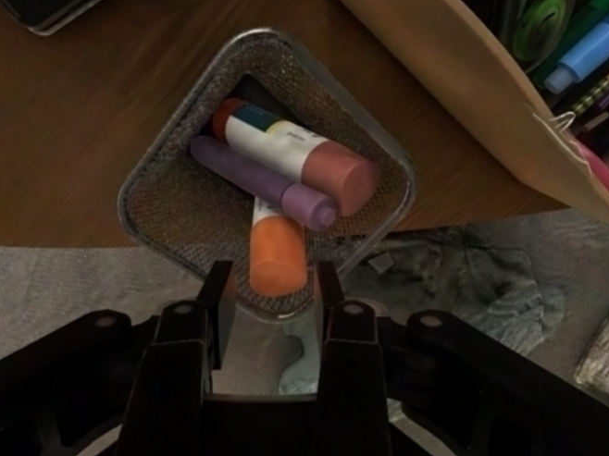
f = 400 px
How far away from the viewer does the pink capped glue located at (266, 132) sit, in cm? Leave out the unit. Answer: 20.3
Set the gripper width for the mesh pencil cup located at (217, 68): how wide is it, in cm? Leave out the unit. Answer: 9.7
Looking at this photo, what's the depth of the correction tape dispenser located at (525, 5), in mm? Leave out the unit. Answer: 182
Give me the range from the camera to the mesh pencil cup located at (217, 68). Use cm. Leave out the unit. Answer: 13.8
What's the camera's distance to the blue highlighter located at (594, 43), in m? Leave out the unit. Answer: 0.200
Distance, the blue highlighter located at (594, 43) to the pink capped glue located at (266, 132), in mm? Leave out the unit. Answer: 169
